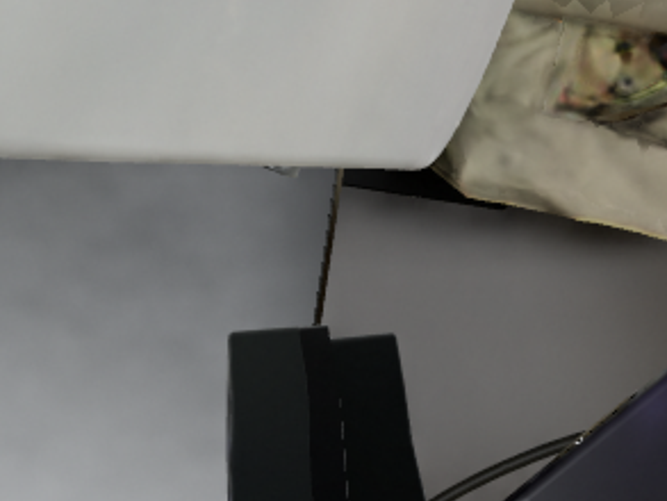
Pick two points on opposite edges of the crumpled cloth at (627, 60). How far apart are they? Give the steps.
True size ~ 6.8 cm
Endpoints: (618, 113), (633, 27)
Size in the image = sqrt((633 - 618)**2 + (113 - 27)**2) = 87 px
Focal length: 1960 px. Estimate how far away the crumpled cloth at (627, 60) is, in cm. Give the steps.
Distance from the camera = focal length * true size / size in the image = 1960 * 6.8 / 87 = 153.2 cm
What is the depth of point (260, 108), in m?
0.188
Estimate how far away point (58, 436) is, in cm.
76.5
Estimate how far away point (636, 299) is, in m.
1.762
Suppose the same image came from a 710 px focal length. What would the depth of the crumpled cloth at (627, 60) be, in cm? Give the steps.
Distance from the camera = focal length * true size / size in the image = 710 * 6.8 / 87 = 55.5 cm
